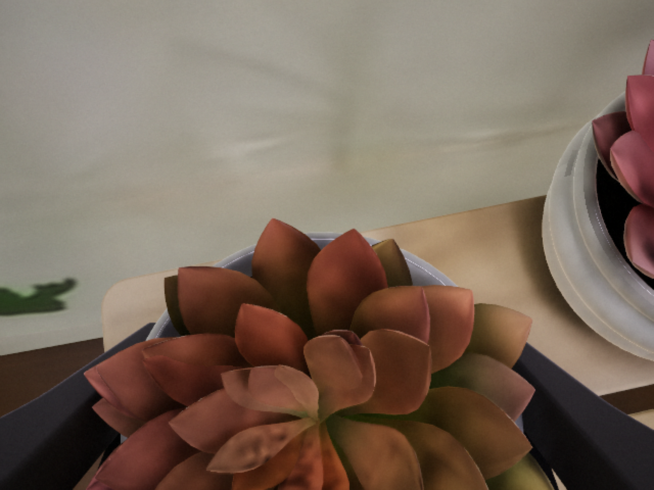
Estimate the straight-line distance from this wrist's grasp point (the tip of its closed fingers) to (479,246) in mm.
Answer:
64

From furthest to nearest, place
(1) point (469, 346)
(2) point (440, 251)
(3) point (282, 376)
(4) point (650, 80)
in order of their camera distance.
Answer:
1. (2) point (440, 251)
2. (4) point (650, 80)
3. (1) point (469, 346)
4. (3) point (282, 376)

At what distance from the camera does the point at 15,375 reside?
34.3 cm

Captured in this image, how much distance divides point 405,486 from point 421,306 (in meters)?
0.019

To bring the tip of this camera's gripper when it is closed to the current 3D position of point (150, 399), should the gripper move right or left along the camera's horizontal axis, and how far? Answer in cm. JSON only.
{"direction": "left", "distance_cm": 2.2}

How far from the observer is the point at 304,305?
9.1 centimetres

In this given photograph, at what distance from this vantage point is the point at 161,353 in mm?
71

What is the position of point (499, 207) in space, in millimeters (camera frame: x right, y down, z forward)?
(46, -10, 168)

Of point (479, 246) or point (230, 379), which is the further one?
point (479, 246)

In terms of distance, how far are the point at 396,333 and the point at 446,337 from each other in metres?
0.015

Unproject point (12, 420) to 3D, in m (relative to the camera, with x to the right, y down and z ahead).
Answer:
(-0.038, 0.021, 0.076)

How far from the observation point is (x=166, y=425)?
7.4 centimetres

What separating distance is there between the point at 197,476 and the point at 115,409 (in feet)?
0.061

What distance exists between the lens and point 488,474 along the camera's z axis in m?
0.069

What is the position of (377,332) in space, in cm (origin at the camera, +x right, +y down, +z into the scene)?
(0.6, 1.0, 7.0)

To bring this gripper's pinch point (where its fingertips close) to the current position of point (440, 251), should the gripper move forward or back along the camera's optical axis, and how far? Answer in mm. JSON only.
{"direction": "forward", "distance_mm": 46}

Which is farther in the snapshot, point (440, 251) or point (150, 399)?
point (440, 251)

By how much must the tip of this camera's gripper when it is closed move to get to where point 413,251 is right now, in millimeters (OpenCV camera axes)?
(23, -18, 46)

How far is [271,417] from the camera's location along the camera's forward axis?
7.5cm

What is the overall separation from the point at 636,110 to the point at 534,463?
6.8 centimetres

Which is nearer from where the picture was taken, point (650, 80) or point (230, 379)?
point (230, 379)

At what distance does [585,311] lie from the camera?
0.463 ft

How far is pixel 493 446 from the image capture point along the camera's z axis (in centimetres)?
6.9

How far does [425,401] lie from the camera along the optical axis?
0.077 m

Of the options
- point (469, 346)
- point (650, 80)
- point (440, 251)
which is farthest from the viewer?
point (440, 251)

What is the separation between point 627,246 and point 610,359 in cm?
5.7
